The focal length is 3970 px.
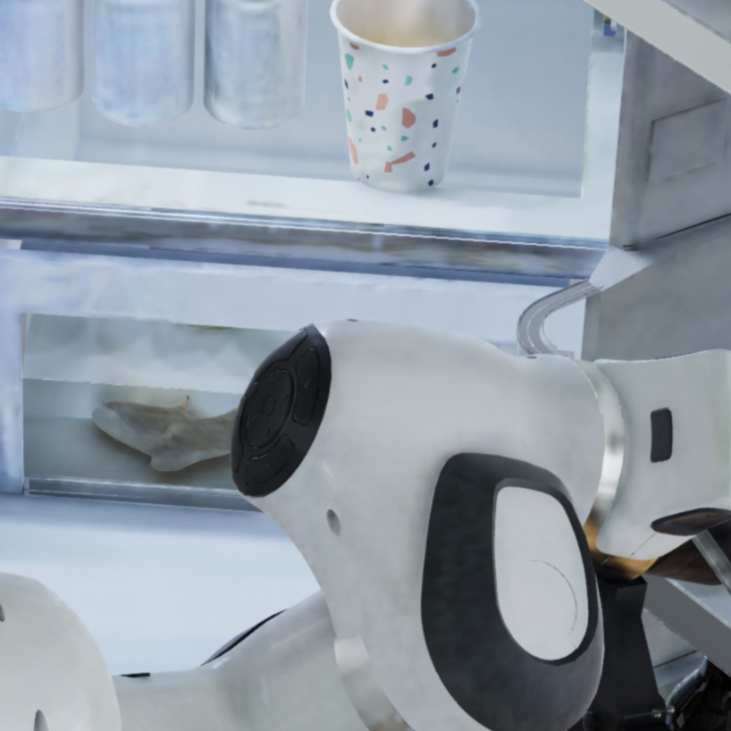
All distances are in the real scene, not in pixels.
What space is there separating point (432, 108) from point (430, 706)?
0.890 m

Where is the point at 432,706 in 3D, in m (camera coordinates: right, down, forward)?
(0.025, 0.127, 1.474)

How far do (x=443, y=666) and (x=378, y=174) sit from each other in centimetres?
91.4

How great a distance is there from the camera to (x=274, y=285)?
2.329 metres

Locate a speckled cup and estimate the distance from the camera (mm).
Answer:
(421, 88), 2307 mm

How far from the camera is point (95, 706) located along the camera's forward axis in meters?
1.348

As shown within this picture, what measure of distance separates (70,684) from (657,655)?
80.4 cm

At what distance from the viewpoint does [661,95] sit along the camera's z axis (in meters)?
1.891

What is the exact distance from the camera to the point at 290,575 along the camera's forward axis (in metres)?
2.377

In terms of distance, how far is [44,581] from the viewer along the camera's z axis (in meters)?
2.363

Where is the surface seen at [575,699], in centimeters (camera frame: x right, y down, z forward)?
(7.9, 12.5, 148.8)

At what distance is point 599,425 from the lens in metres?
1.553

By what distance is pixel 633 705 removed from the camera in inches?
62.44

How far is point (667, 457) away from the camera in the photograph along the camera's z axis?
1.546 meters

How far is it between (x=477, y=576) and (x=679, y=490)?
0.363ft

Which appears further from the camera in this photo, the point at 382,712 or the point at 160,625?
the point at 160,625

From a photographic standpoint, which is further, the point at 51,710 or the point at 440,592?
the point at 440,592

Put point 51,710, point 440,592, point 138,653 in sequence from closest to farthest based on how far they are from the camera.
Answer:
point 51,710
point 440,592
point 138,653
